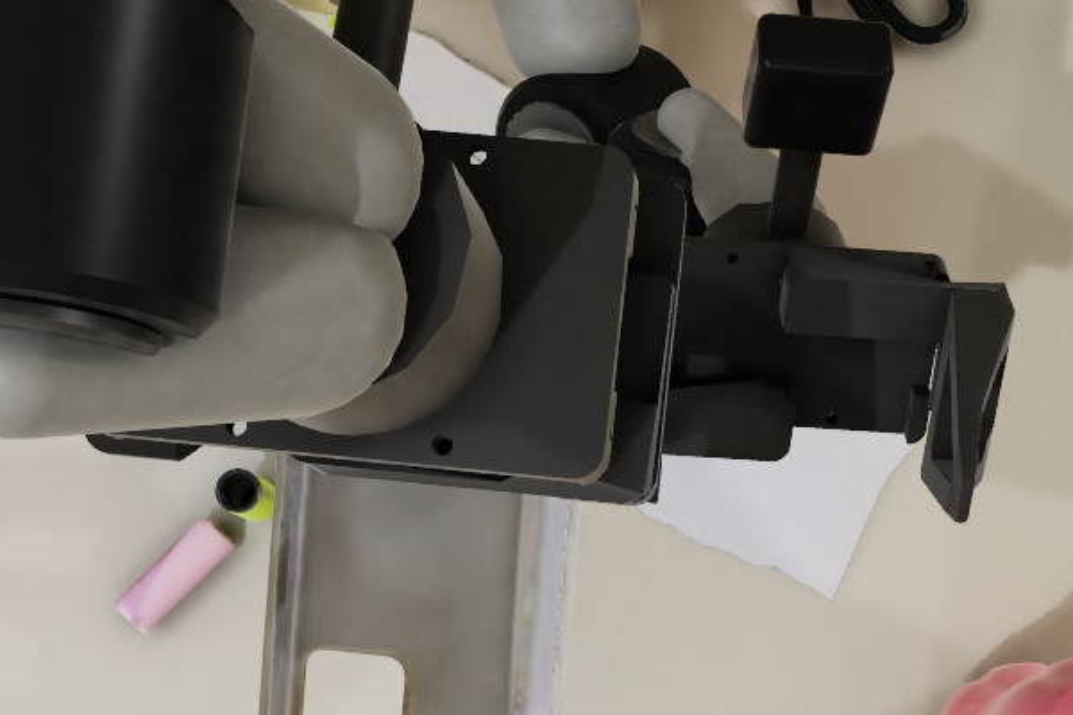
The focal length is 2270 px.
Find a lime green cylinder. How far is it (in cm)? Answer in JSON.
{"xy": [261, 510], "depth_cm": 90.3}
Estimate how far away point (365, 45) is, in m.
0.419
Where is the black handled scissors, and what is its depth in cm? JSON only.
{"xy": [955, 22], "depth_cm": 95.0}
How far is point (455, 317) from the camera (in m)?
0.393
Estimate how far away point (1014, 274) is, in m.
0.948
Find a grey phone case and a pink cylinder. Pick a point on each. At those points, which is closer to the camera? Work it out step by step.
Grey phone case: at (385, 558), depth: about 54.5 cm
Pink cylinder: at (165, 571), depth: about 90.9 cm
Comparison: 54.5 < 90.9
Closer: grey phone case
